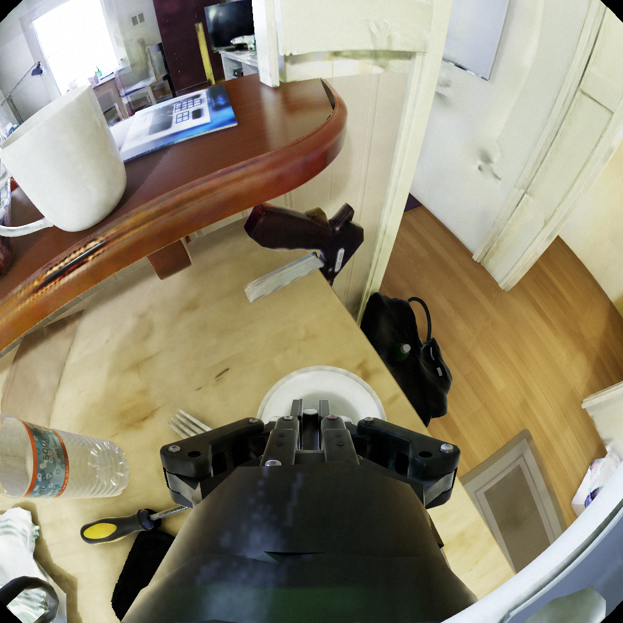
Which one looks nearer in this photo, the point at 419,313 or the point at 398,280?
the point at 419,313

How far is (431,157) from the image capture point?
4.739ft

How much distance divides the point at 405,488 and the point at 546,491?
159.2cm

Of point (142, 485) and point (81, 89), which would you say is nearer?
point (81, 89)

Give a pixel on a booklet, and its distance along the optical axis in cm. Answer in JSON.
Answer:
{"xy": [218, 116], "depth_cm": 24.9}

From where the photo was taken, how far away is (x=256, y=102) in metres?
0.27

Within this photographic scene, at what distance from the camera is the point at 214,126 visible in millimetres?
237

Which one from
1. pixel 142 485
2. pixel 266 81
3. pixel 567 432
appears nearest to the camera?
pixel 142 485

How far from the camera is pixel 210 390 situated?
0.922 feet

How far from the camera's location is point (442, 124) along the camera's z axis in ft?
4.04

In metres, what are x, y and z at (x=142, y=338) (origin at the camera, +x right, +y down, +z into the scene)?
(-0.202, 0.032, 0.309)

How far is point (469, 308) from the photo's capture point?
4.459 ft

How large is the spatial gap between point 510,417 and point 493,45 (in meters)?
1.67

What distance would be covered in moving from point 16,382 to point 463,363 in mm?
1501

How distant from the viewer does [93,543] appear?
0.17 meters

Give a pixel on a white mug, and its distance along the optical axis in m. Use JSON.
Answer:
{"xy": [80, 160], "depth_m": 0.131}

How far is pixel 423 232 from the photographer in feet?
5.27

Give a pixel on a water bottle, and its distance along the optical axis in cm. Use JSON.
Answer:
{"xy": [31, 461], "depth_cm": 11.4}

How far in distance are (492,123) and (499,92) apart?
16.6cm

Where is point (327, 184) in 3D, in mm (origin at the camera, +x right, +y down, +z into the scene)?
(28, -232, 502)
